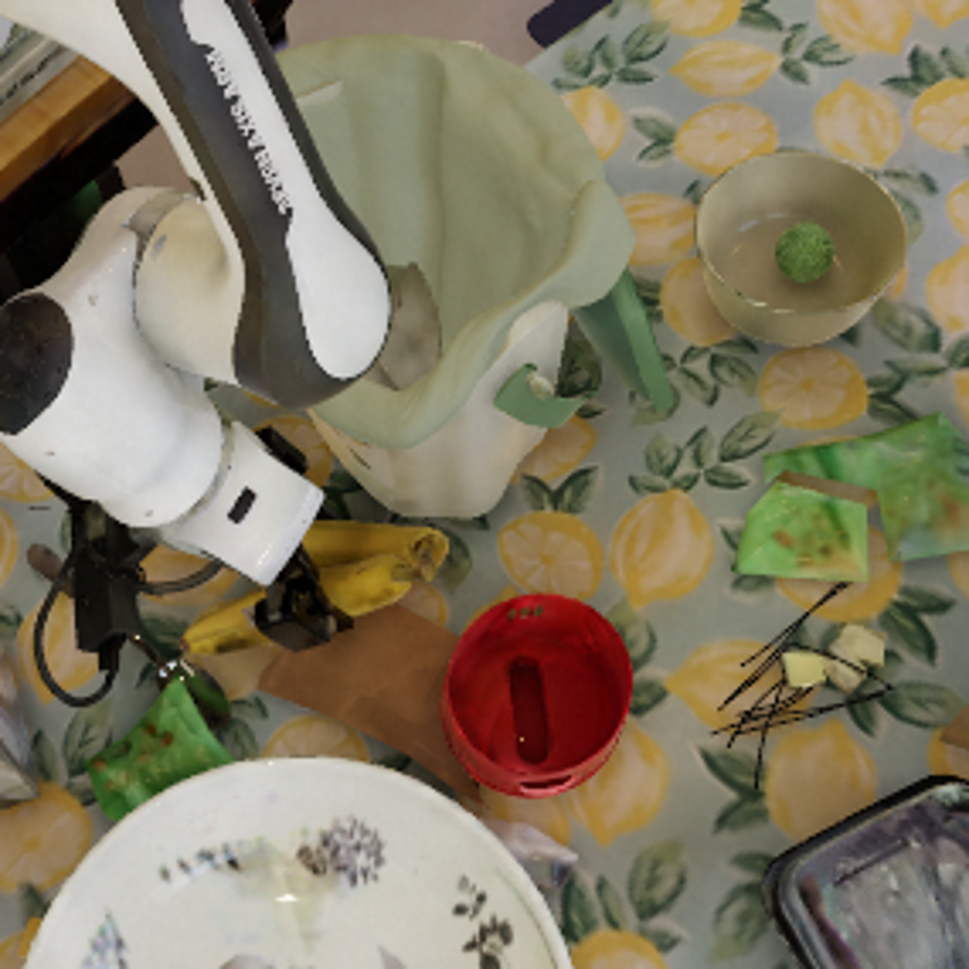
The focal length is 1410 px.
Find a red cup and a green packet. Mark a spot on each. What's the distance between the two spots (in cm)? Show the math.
Red cup: at (511, 715), depth ~ 92.0 cm
Green packet: at (943, 474), depth ~ 96.0 cm
Gap across the image ~ 34.0 cm
Depth gap = 96.0 - 92.0 = 4.0 cm
Distance = sqrt(gap across the image**2 + depth gap**2) = sqrt(34.0**2 + 4.0**2) = 34.2 cm
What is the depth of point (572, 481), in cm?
101.1
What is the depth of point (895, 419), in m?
1.00
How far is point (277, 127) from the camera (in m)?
0.65
